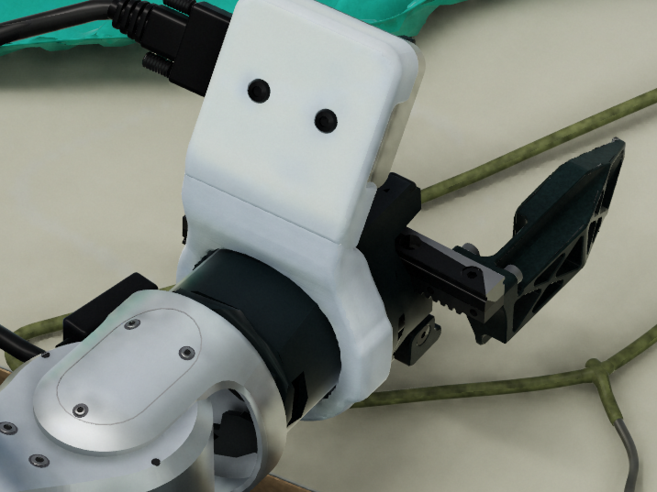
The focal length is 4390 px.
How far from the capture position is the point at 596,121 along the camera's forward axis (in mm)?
1282

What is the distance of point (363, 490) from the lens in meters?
1.21

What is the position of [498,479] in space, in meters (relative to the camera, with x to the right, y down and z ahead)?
(0.047, 0.065, 1.213)

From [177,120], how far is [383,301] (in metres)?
0.16

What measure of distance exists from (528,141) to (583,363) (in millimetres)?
83

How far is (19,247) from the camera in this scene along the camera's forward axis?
1273mm

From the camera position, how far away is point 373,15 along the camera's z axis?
1316mm

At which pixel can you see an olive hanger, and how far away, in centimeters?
(593, 371), 122.6 centimeters

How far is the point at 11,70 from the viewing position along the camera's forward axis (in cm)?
131.6

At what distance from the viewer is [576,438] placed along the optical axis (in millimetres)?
1221

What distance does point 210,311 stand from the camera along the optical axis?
112.9 centimetres

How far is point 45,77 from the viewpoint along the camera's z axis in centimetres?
131.3

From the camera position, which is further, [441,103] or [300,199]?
[441,103]

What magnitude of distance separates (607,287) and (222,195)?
0.512 ft

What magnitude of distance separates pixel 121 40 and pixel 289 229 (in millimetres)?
187

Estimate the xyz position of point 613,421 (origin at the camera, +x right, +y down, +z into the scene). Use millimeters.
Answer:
(79, 49, 1218)
